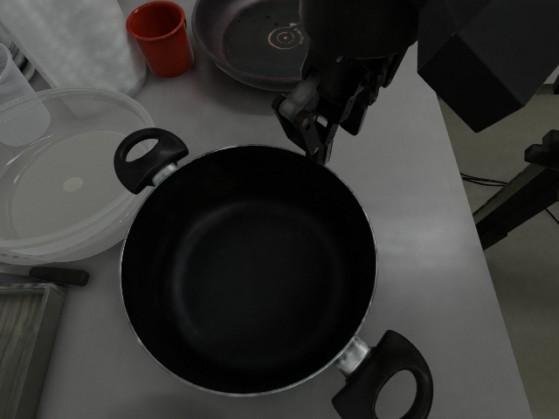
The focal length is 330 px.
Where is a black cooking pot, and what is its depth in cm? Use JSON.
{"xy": [270, 250], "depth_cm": 42.2}
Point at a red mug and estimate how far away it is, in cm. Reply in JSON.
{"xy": [162, 49], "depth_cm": 51.4}
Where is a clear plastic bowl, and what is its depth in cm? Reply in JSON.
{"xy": [17, 189], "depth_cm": 45.5}
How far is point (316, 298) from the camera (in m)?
0.394
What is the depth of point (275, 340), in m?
0.377
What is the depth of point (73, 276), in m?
0.411
